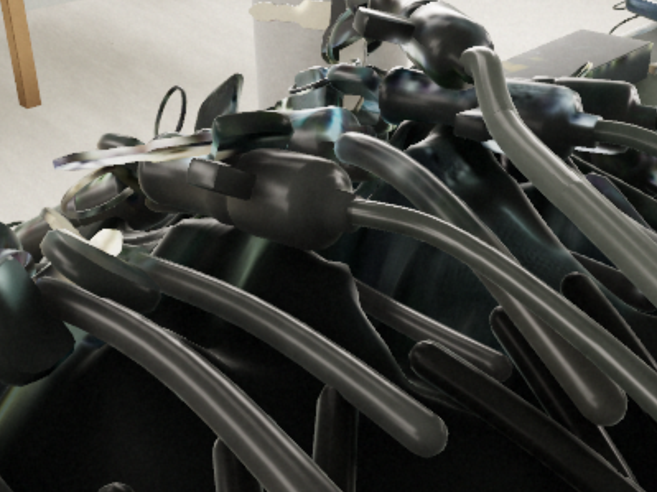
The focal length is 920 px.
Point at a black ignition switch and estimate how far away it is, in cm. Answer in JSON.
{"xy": [257, 183], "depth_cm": 20.3}
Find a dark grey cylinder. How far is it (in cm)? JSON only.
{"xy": [424, 18], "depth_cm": 24.7}
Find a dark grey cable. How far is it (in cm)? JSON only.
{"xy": [433, 433], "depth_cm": 14.7}
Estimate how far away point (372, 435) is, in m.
0.171
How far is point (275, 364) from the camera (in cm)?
18.6
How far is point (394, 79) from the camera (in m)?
0.263
